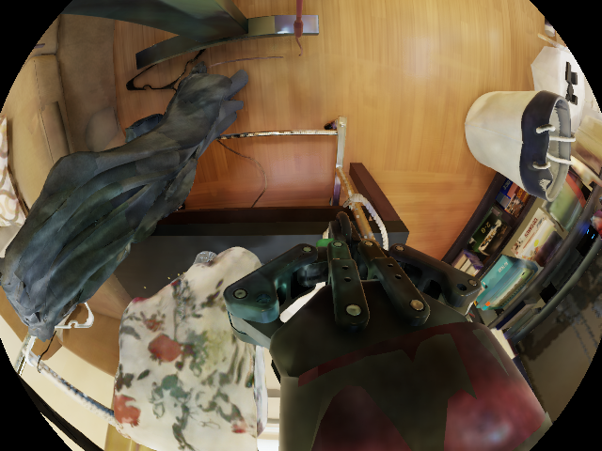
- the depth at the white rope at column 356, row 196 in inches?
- 15.9 inches
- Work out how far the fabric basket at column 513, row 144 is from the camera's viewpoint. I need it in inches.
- 18.9 inches
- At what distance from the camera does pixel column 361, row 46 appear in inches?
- 22.4 inches
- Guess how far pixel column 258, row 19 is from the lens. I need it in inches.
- 16.8 inches
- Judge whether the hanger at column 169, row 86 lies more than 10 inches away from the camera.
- yes
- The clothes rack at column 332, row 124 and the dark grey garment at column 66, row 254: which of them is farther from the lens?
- the clothes rack
